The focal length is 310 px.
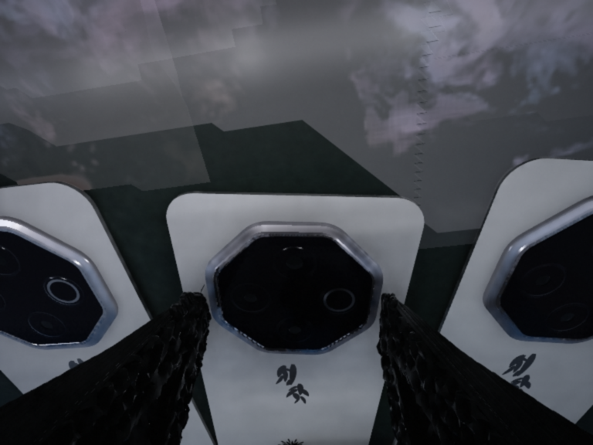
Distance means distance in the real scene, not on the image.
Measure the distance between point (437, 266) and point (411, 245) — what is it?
14 mm

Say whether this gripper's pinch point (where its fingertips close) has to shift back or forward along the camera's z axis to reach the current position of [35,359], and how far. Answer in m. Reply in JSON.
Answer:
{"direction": "forward", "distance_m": 0.025}

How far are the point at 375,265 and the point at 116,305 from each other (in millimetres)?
90

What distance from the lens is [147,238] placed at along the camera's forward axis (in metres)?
0.096

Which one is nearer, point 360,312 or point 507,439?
point 507,439

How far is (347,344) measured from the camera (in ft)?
0.376

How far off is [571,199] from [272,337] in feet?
0.328

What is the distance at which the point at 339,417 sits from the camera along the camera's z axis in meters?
0.139

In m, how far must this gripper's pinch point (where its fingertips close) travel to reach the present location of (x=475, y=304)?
0.061

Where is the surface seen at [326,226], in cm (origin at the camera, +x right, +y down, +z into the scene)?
(0.9, 0.1, 8.8)

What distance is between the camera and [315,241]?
8.9 centimetres

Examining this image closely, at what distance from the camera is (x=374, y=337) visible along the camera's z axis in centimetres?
11.2

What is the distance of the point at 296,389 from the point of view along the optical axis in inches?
5.09

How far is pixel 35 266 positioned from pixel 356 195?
0.103 metres

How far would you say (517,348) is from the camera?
113 mm

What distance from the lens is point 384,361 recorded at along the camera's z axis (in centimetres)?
9.2

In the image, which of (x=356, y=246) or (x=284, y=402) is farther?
(x=284, y=402)

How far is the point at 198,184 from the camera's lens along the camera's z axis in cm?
8.6

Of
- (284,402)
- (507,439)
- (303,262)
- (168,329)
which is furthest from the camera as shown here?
(284,402)

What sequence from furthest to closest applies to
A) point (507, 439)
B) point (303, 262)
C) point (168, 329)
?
point (303, 262), point (168, 329), point (507, 439)

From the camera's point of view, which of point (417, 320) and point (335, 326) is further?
point (335, 326)

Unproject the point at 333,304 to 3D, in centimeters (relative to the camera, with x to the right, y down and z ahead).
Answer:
(1.2, 2.7, 10.2)

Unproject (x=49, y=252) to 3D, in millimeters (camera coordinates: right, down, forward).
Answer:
(-76, 9, 94)

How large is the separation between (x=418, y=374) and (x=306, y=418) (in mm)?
97

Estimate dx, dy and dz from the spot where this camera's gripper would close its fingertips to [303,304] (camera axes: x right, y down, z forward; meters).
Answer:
(0.003, -0.001, 0.003)

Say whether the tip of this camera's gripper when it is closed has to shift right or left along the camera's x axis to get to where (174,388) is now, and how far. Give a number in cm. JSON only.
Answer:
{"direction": "left", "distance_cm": 3.0}

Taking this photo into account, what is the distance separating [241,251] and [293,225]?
1.8 cm
